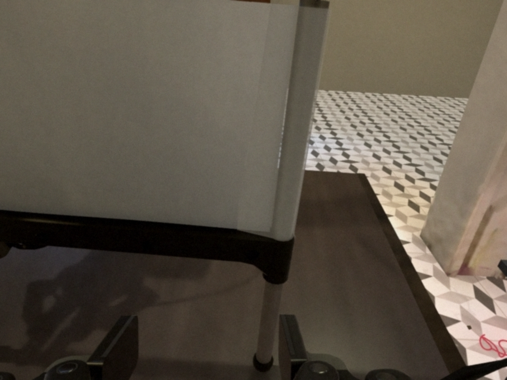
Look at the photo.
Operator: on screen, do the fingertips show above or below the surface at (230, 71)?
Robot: Below
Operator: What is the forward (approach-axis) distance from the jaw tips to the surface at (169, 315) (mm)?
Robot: 206mm
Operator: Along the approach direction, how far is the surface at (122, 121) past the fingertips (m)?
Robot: 0.050m
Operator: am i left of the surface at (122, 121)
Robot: No
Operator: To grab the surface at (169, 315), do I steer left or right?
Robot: Left
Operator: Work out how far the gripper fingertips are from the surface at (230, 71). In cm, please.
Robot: 12.7cm
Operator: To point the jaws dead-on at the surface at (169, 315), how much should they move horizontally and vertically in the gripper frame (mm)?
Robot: Left by 63mm / down by 86mm
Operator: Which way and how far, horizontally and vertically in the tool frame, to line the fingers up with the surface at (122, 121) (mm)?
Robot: Left by 53mm / up by 98mm
